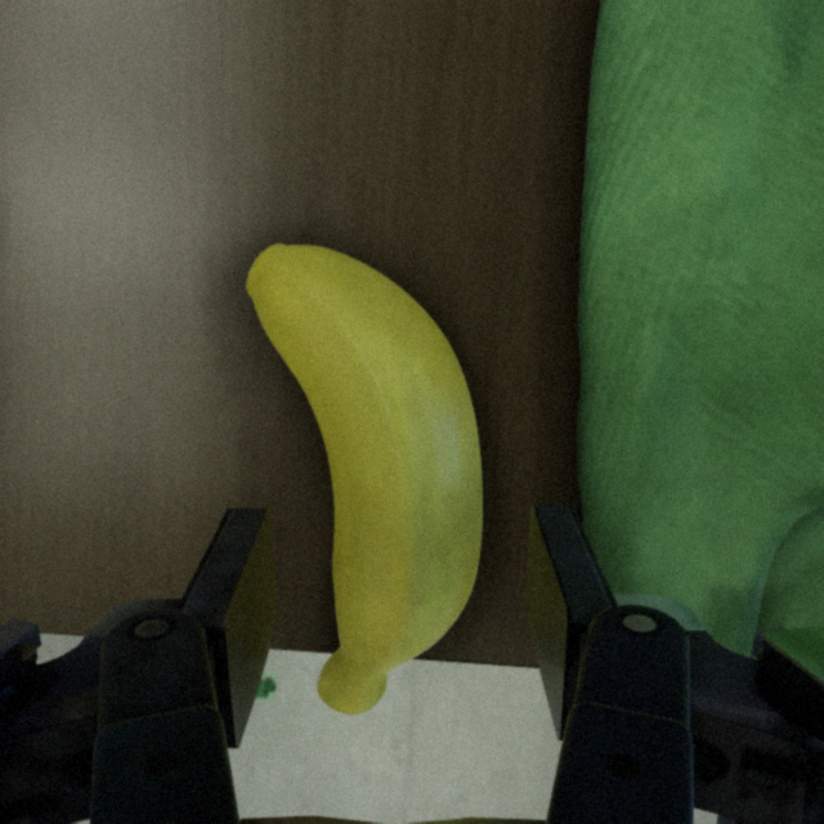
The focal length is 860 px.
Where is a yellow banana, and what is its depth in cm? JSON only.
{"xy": [389, 502], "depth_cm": 15.2}
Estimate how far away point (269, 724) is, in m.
0.995
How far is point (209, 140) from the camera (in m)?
0.168
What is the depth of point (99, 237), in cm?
17.2
